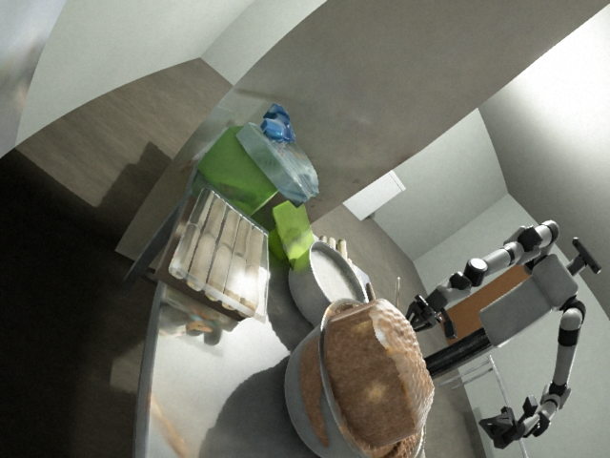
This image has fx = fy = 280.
What distance is the blue packet at <281, 121> from the camera at?
1. 52.0 centimetres 2. 138.8 centimetres 3. 85.0 centimetres
1. 52.0 centimetres

In this picture, how far from the camera is the spot at pixel <331, 298>?
1. 110.9 centimetres 2. 52.6 centimetres 3. 24.9 centimetres 4. 233.9 centimetres
2. 52.6 centimetres

Distance of the spot at pixel <64, 218> from the lens?
1. 75.1 centimetres 2. 164.2 centimetres 3. 34.3 centimetres 4. 15.7 centimetres
1. 75.1 centimetres

Between the spot at pixel <28, 364> and the spot at pixel <113, 221>, which is at greater depth?
1. the spot at pixel <28, 364> 2. the spot at pixel <113, 221>
2. the spot at pixel <113, 221>

Between the blue packet at <281, 121> and the spot at pixel <64, 218>, what's the distance?
1. 183.3 centimetres 2. 21.7 centimetres 3. 90.0 centimetres 4. 44.2 centimetres
3. 90.0 centimetres

Can you tell if the spot at pixel <329, 205> is more than 50 centimetres away from the camera?
1. Yes 2. No
1. Yes

Determine whether the spot at pixel <107, 450> is positioned at a distance of less than 20 centimetres from the camera.
1. No 2. Yes
1. No

what is distance of the spot at pixel <84, 80> to the camera
1. 155.8 centimetres 2. 89.7 centimetres
2. 89.7 centimetres

